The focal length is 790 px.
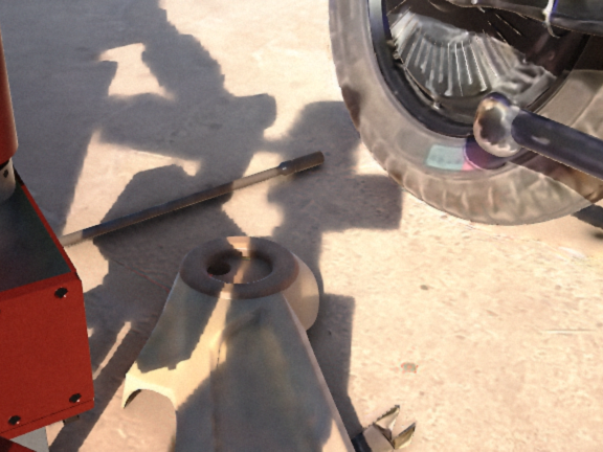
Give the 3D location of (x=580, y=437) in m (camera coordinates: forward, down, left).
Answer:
(0.517, 0.140, -0.184)

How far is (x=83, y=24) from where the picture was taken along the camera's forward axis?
40.10 inches

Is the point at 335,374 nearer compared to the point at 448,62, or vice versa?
the point at 335,374

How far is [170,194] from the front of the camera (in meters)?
0.71

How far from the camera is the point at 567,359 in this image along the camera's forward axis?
577mm

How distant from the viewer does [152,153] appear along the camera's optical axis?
76.1 cm

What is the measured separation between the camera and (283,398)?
474 mm

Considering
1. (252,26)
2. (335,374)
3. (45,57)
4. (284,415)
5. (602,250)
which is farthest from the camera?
(252,26)

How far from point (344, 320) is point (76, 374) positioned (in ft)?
0.96

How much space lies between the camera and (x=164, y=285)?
0.62 m

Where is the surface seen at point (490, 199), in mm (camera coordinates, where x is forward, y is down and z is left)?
(622, -21, -150)

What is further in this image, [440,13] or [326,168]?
[326,168]

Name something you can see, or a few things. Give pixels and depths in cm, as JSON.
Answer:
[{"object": "beige side panel", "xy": [208, 368], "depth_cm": 48.0}]

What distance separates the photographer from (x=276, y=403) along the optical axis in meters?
0.47

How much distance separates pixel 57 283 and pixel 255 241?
29.6 centimetres

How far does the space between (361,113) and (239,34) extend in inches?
13.25

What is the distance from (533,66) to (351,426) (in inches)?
11.67

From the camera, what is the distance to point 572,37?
0.57m
